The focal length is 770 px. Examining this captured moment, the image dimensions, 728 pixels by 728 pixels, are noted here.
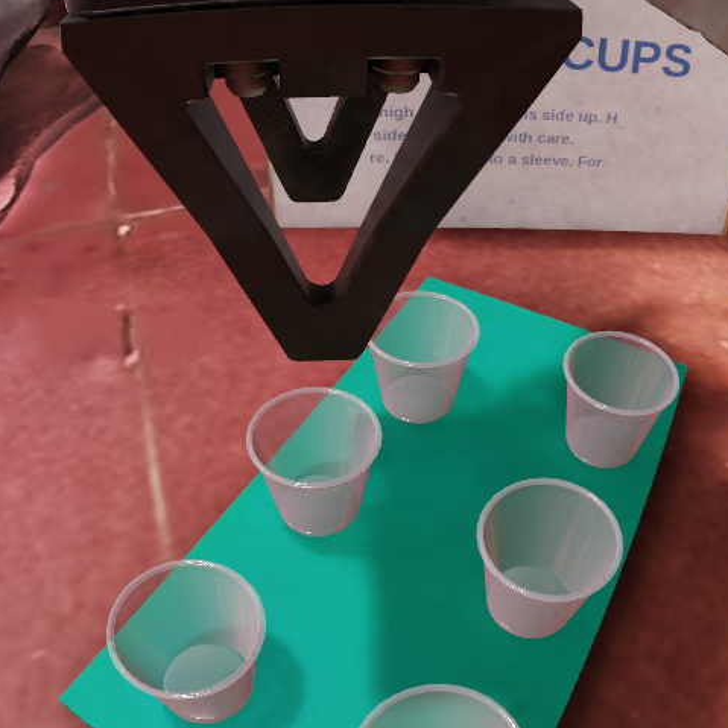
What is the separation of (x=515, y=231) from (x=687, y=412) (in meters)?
0.141

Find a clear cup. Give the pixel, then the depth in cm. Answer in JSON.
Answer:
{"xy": [189, 626], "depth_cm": 21.1}

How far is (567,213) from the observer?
0.385m

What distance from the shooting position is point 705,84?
1.087 ft

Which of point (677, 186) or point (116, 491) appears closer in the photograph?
point (116, 491)

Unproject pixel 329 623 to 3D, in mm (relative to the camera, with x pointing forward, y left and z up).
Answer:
(223, 10, -78)

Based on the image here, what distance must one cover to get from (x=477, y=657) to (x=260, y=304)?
0.441ft

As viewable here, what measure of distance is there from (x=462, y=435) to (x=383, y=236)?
163mm

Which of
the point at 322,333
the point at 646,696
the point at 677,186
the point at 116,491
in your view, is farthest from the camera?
the point at 677,186

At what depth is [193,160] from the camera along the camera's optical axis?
10.8 centimetres

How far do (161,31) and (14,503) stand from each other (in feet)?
0.732

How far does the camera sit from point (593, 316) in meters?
0.339

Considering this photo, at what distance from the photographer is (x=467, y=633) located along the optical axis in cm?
22.0

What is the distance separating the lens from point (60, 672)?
0.213 metres

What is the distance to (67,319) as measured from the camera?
0.341 metres

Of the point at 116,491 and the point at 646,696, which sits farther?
the point at 116,491

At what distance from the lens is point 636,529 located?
0.246 m

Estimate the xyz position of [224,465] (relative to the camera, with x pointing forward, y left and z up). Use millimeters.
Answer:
(277, 51, -37)
